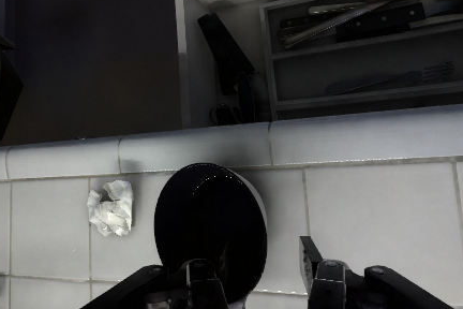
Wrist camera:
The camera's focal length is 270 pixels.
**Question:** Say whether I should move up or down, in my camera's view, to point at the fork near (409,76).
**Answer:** Up

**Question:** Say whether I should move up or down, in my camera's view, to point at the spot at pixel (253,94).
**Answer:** Up

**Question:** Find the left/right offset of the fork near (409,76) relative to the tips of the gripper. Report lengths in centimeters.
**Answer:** 20.3 cm right

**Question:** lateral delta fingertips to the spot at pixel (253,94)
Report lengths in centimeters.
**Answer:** 1.2 cm left

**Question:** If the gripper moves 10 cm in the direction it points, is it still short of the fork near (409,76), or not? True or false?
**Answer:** True

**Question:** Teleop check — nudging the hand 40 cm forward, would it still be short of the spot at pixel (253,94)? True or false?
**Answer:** False

